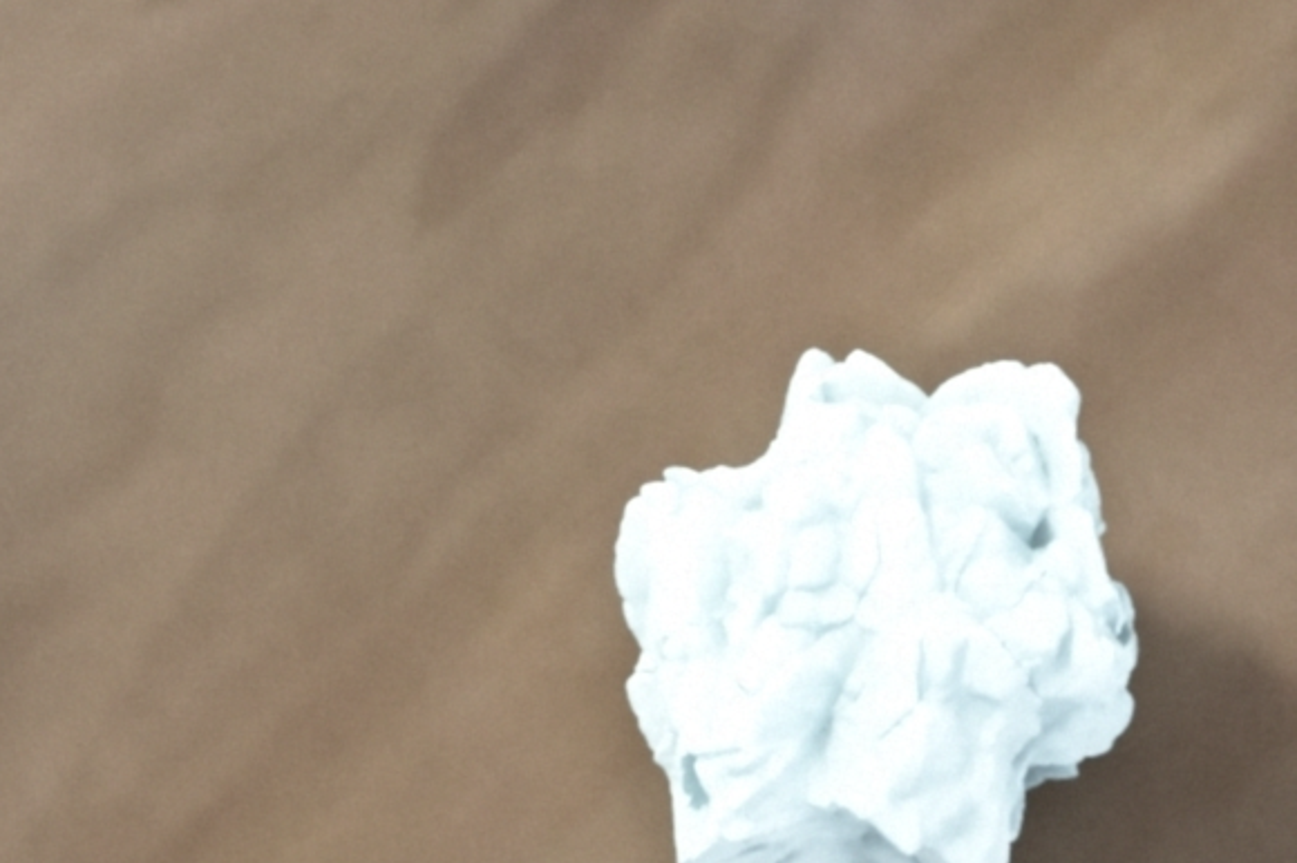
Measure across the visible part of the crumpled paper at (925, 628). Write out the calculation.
Real span ≈ 6.6 cm
Endpoints: (641, 658), (1131, 607)
Span in the image = √((1131 - 641)² + (658 - 607)²) = 493 px
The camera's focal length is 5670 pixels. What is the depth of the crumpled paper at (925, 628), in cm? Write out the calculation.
Distance from the camera = focal length · real span / span in the image = 5670 · 6.6 / 493 = 75.9 cm
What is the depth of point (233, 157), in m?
0.82
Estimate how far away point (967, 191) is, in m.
0.82
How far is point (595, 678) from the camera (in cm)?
80.6
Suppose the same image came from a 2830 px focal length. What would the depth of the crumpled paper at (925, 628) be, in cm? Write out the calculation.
Distance from the camera = focal length · real span / span in the image = 2830 · 6.6 / 493 = 37.9 cm
